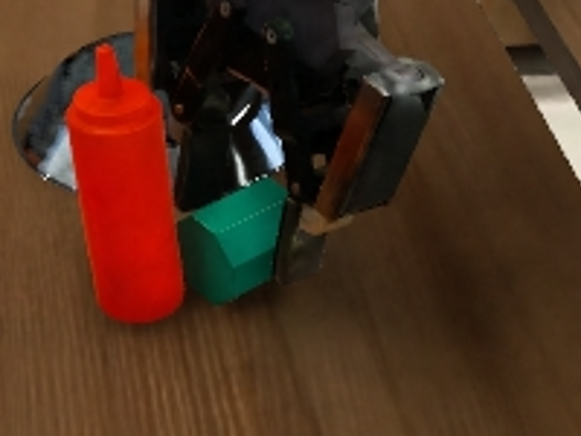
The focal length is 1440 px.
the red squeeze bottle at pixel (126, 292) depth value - 22.2 inches.
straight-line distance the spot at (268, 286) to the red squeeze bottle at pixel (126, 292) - 2.4 inches.
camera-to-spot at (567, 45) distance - 19.4 inches.
